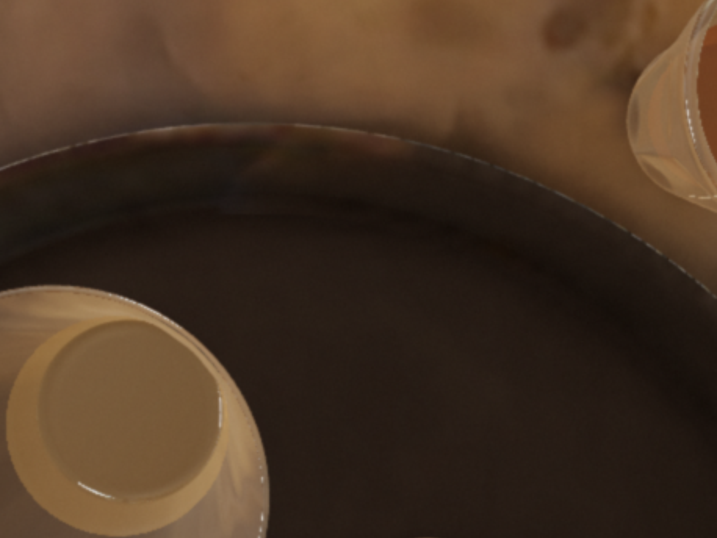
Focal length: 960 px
Q: Range to the plain glass near <30, 487>? (in inches) Format: JSON
A: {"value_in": 9.1}
Q: Range to point <331, 249>? (in inches) Format: JSON
A: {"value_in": 10.1}
Q: Range to point <274, 240>? (in inches) Format: JSON
A: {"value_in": 10.1}
Q: Range to point <409, 340>? (in inches) Format: JSON
A: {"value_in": 10.2}
Q: Range to point <337, 171>? (in inches) Format: JSON
A: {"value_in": 9.5}
Q: Range to point <669, 322>? (in inches) Format: JSON
A: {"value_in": 9.9}
Q: Measure the plain glass near <30, 487> to point <337, 171>, straight line. (in inches) Format: JSON
A: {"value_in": 4.3}
Q: Are the camera and point <484, 80> separated by more than 5 inches? Format: JSON
A: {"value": true}
